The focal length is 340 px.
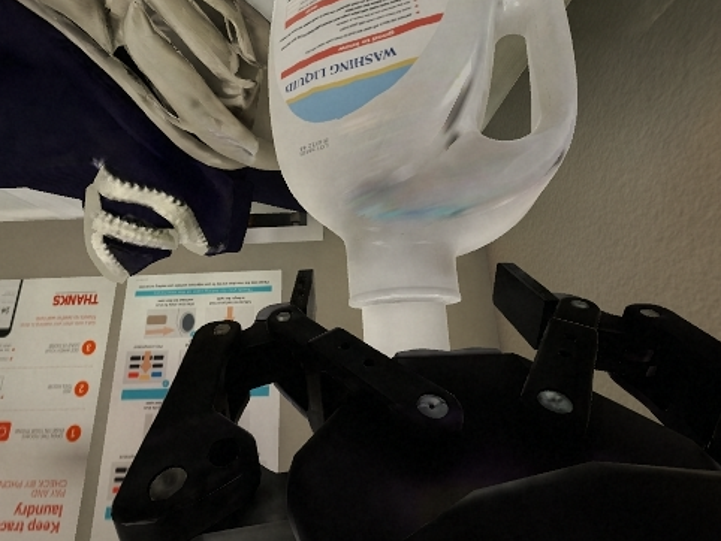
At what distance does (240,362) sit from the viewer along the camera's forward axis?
10.4cm

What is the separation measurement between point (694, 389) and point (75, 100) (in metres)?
0.417

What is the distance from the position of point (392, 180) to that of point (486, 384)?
0.106m

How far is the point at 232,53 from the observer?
0.270 meters

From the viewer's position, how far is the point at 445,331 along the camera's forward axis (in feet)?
0.582

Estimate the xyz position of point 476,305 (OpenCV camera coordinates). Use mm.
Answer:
(281, 78, 845)

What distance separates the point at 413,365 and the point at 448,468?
0.095 ft

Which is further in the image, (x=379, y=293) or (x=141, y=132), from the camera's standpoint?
(x=141, y=132)

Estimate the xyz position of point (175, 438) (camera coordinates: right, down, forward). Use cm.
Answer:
(-3.7, 3.3, 6.9)

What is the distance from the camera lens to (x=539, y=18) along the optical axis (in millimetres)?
180

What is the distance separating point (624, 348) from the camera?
0.371 feet

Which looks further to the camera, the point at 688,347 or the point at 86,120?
the point at 86,120

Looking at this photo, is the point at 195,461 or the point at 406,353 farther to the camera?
the point at 406,353

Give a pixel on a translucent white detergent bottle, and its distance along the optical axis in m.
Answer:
(359, 118), 0.166 m

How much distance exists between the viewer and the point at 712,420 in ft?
0.321

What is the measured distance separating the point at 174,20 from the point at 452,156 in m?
0.244

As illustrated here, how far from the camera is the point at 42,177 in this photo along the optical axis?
295 mm

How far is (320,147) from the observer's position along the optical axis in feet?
0.563
